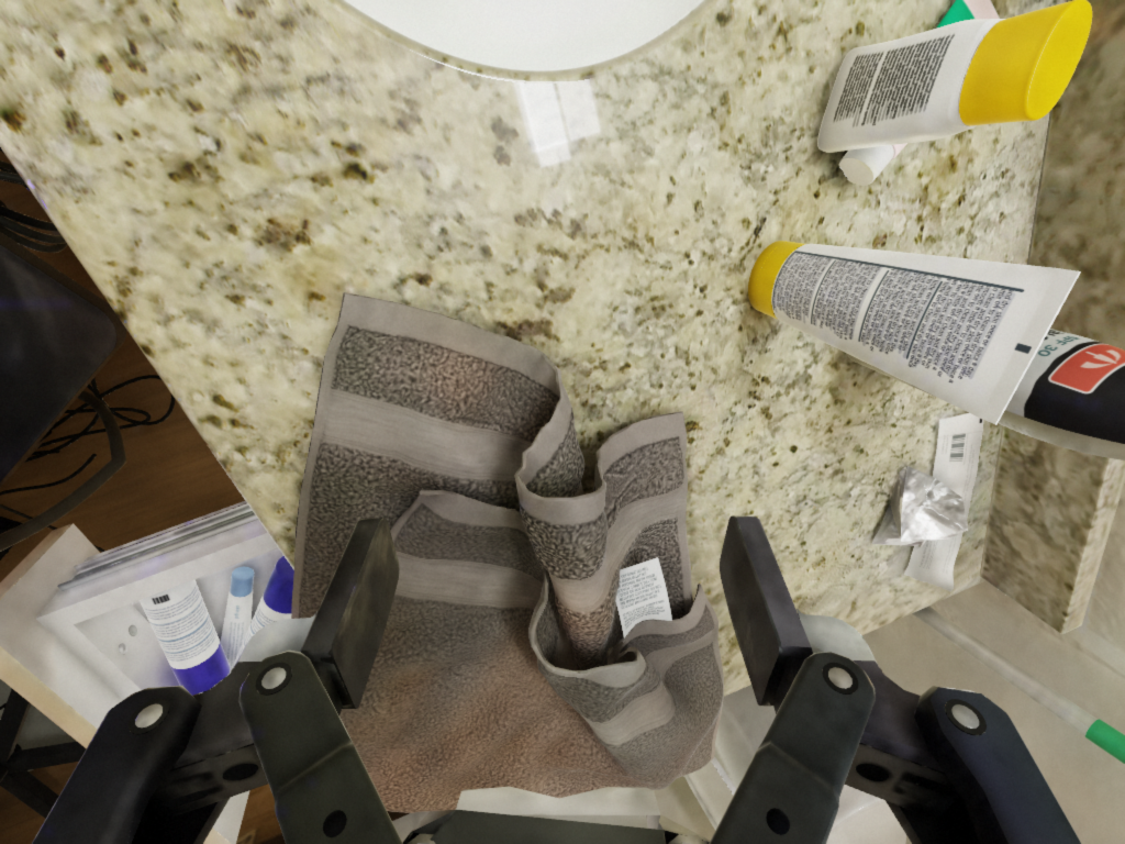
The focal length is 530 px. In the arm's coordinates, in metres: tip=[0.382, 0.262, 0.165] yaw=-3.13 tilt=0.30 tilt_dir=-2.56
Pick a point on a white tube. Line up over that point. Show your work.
White tube: pixel (983, 329)
Spot straight below the gripper: (484, 338)
Offset right in the picture ~ 0.182 m
Offset up in the picture ~ 0.028 m
Picture right, in the arm's axes = (cos(yaw), sin(yaw)) = (cos(-3.13), sin(-3.13)) = (-1.000, -0.012)
Picture up, in the arm's axes = (-sin(yaw), cos(yaw)) = (0.012, -1.000)
Move = offset right * picture right + offset up * picture up = 0.182 * (-1.000, -0.012) + 0.028 * (0.012, -1.000) = (-0.182, -0.030) m
New position = tip + move = (0.382, 0.262) + (-0.182, -0.030) = (0.200, 0.232) m
Length of the move = sqrt((-0.182)**2 + (-0.030)**2) = 0.184 m
Lined up to begin with (within 0.02 m)? 0.184 >= 0.02, so no
